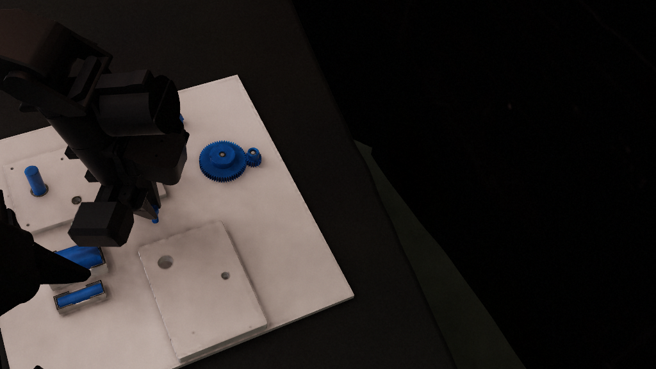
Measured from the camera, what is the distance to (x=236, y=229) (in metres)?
0.883

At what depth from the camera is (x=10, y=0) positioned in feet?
3.553

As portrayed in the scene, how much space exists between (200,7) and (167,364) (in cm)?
58.5

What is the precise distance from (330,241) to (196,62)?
357 millimetres

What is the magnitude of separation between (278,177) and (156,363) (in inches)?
11.29

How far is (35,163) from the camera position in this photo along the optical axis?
901mm

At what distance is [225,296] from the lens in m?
0.815

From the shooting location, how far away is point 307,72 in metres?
1.052

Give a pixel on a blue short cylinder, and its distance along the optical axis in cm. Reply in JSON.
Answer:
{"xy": [38, 189], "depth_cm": 86.6}

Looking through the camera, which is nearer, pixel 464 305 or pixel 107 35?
pixel 107 35

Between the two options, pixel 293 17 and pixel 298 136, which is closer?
pixel 298 136

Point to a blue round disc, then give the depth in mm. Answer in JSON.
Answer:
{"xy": [234, 156], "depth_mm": 921}

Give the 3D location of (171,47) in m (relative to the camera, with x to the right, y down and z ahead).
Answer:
(-0.235, -0.206, 1.058)

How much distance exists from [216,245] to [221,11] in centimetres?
43.6

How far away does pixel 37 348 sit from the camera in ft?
2.539

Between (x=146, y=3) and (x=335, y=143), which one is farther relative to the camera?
(x=146, y=3)

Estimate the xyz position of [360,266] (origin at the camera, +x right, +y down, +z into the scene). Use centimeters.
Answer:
(4.0, 10.2, 87.6)

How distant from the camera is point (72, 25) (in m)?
1.066

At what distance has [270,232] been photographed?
885 millimetres
